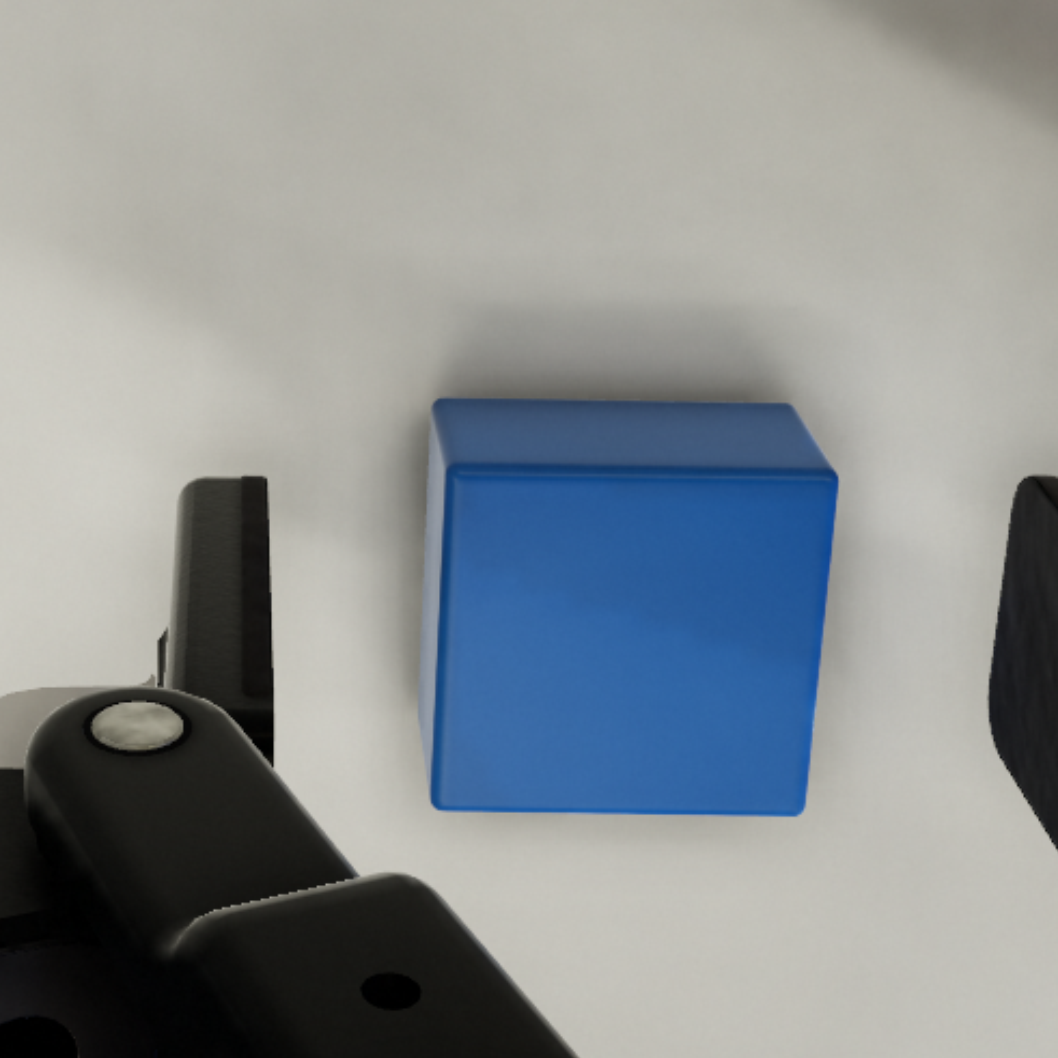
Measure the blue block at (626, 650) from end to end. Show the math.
Real size: about 3.2 cm
Opposite edges: (624, 814), (631, 401)
Size in the image = sqrt((631 - 624)^2 + (814 - 401)^2) = 413 px
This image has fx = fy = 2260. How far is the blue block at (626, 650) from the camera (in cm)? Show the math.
Distance = focal length * real size / size in the image = 2260 * 3.2 / 413 = 17.5 cm
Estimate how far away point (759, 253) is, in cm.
17.6
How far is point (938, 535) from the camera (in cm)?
18.3
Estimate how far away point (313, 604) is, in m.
0.185
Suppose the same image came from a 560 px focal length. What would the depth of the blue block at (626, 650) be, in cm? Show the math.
Distance = focal length * real size / size in the image = 560 * 3.2 / 413 = 4.3 cm
